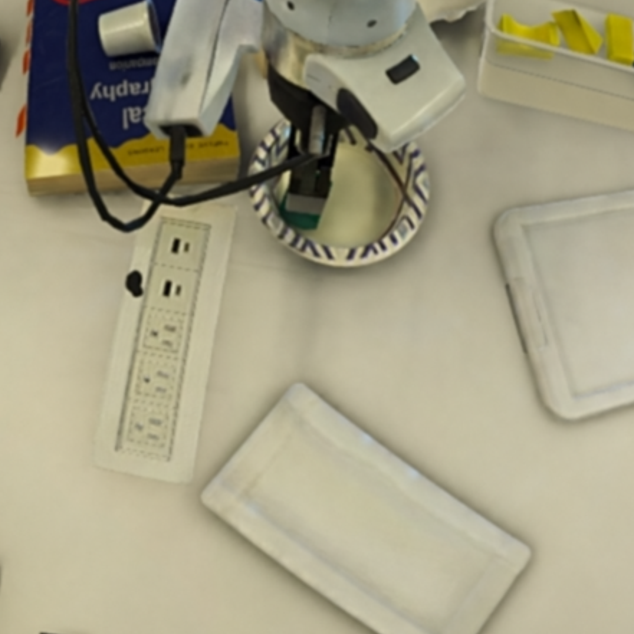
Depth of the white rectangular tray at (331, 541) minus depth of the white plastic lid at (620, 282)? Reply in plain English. Just about -93 mm.
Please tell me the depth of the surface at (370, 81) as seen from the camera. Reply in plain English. About 383 mm from the camera.
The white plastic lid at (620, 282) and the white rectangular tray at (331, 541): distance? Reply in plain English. approx 342 mm
